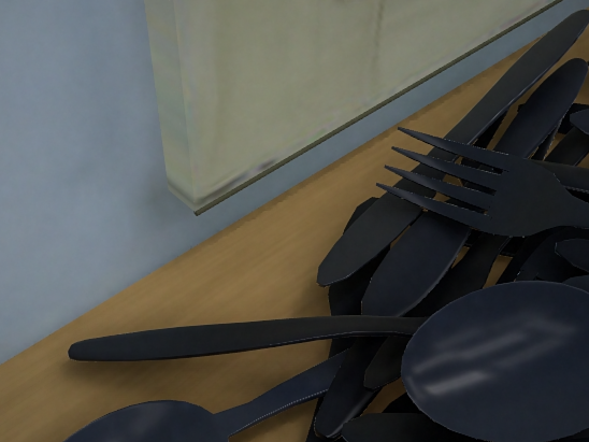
How much distance separates the camera from the surface at (316, 378)? Tell me briefly.

Depth: 24.3 cm.

How distant is the surface at (548, 203) from the surface at (483, 432)? Tell me briefly.

7.4 cm or so.

Which of these is closer to the viewer: the surface at (548, 203) or the surface at (383, 103)? Tell me briefly.

The surface at (548, 203), by the look of it.

